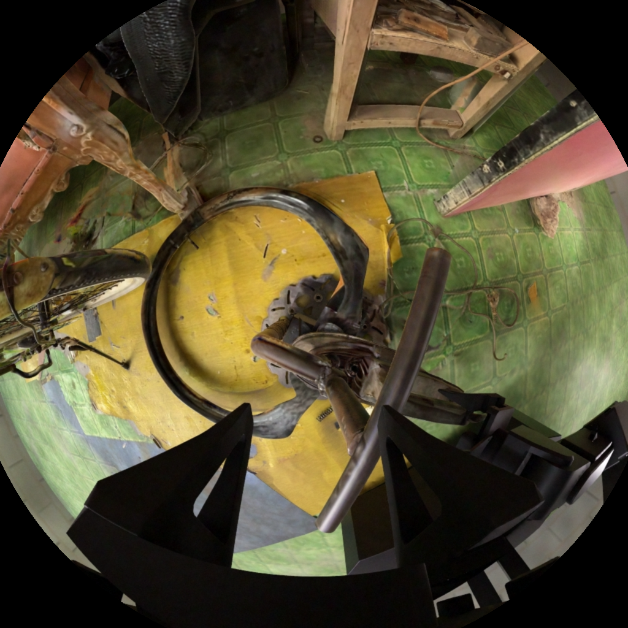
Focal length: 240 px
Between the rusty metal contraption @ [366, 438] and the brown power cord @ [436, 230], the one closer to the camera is the rusty metal contraption.
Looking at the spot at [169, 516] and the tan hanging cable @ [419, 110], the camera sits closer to the spot at [169, 516].
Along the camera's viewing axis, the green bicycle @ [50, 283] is 13.7 cm out.
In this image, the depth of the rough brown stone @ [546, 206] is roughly 46.0 cm.
